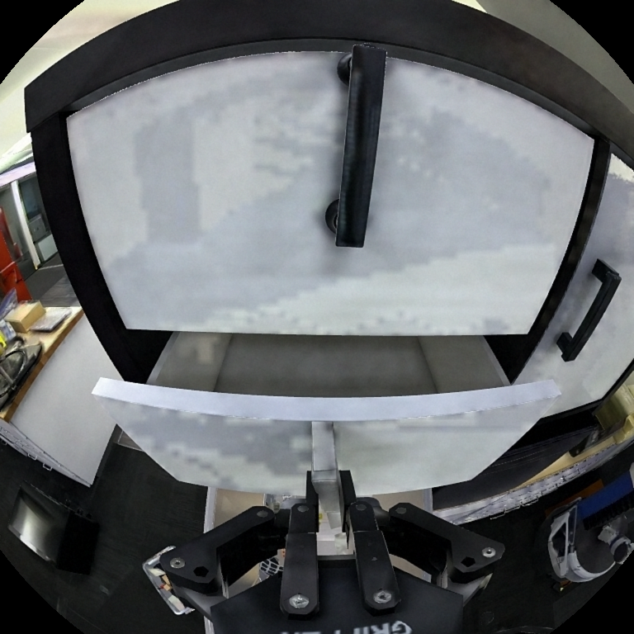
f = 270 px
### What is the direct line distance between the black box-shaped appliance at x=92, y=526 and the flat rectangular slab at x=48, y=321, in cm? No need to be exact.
122

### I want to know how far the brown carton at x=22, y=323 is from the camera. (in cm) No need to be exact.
91

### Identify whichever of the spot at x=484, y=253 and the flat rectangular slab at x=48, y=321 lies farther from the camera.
flat rectangular slab at x=48, y=321

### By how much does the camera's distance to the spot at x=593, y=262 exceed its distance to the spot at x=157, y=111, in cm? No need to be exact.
4

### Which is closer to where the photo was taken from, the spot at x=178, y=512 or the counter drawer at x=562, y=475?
counter drawer at x=562, y=475

